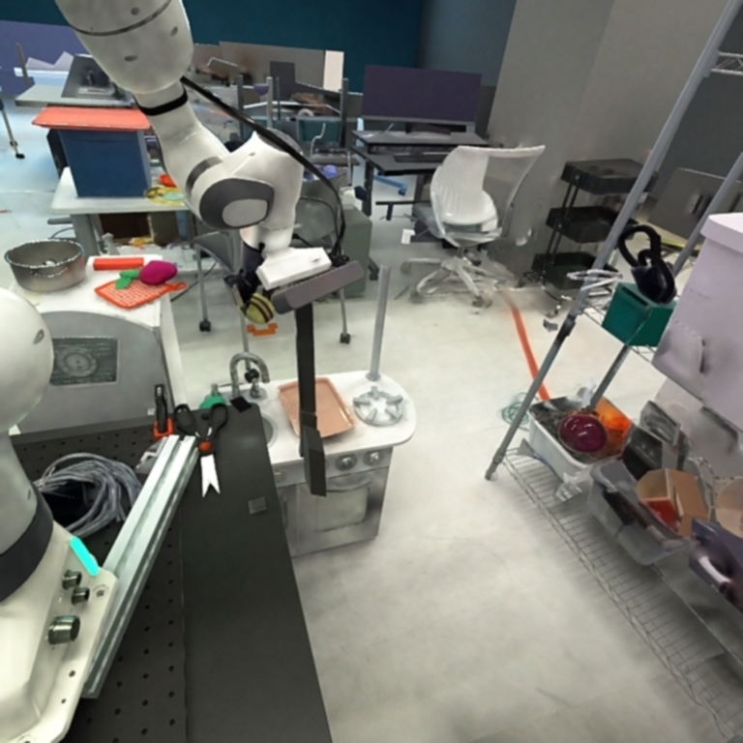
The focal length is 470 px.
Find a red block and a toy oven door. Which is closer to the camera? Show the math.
Red block: pixel (106, 265), depth ≈ 93.9 cm
Toy oven door: pixel (321, 518), depth ≈ 129.0 cm
Comparison: 93.9 < 129.0
Closer: red block
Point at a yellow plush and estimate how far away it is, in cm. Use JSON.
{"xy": [261, 313], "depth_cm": 92.1}
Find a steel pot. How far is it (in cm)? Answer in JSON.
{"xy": [24, 257], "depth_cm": 89.0}
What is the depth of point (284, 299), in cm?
62.5
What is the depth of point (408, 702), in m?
1.113
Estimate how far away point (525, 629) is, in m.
1.278
